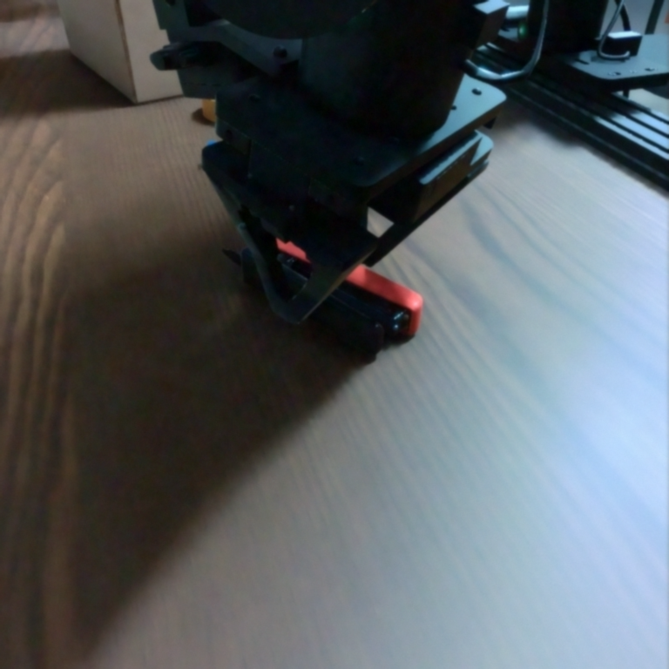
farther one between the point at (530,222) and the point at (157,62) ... The point at (530,222).
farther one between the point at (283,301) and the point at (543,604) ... The point at (283,301).
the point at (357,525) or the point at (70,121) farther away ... The point at (70,121).
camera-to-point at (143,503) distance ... 0.219 metres.
